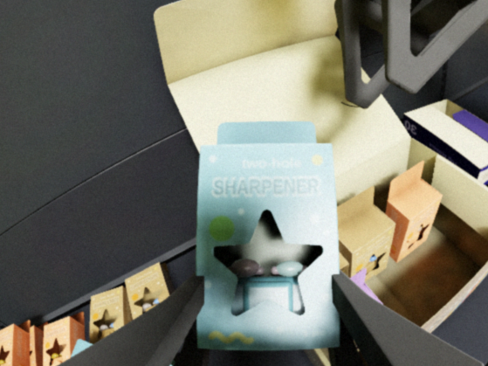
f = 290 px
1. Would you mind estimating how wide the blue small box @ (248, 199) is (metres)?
roughly 0.050m
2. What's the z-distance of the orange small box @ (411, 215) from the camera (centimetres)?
roughly 24.2cm
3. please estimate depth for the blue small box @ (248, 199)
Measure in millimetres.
roughly 103mm
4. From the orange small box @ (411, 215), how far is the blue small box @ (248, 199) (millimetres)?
roughly 197mm
